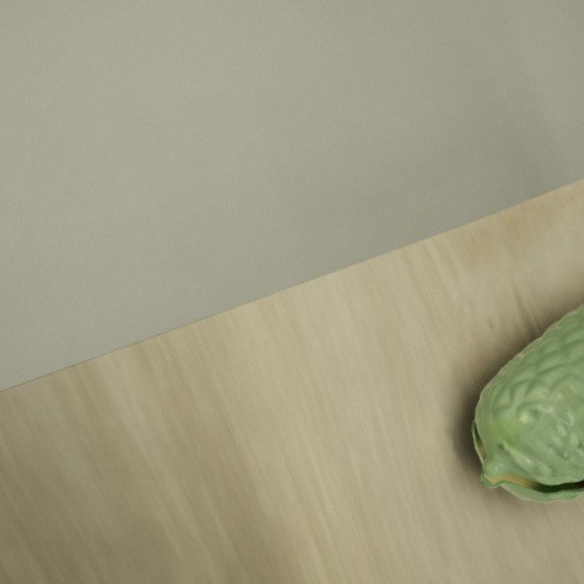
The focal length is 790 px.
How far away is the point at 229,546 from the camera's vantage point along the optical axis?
0.208 meters

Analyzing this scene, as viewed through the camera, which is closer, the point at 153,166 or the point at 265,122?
the point at 153,166

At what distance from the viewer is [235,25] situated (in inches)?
42.34

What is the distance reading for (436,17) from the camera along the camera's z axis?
119.5 centimetres

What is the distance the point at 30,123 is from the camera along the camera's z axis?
95.6cm

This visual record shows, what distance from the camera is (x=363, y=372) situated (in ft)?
0.753

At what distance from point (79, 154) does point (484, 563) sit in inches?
33.17

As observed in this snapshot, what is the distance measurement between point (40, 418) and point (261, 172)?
876mm

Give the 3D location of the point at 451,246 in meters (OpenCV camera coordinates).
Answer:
(0.050, -0.014, 0.247)

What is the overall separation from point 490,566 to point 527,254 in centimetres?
9.8

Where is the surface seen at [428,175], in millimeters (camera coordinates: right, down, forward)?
(198, -168, 1141)

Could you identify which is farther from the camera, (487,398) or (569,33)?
(569,33)

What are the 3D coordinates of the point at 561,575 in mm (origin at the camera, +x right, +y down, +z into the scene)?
(83, 87, 241)

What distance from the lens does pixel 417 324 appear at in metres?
0.238

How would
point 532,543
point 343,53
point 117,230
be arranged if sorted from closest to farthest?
point 532,543
point 117,230
point 343,53

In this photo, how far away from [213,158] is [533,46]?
1.890ft

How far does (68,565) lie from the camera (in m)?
0.193

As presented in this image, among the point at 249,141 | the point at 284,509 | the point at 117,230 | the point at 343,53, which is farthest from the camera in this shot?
the point at 343,53

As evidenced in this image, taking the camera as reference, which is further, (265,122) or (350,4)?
(350,4)

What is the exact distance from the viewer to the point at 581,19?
1.296 metres

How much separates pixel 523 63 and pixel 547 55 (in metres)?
0.051

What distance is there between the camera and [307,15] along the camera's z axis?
1118mm

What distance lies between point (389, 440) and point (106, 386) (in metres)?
0.083
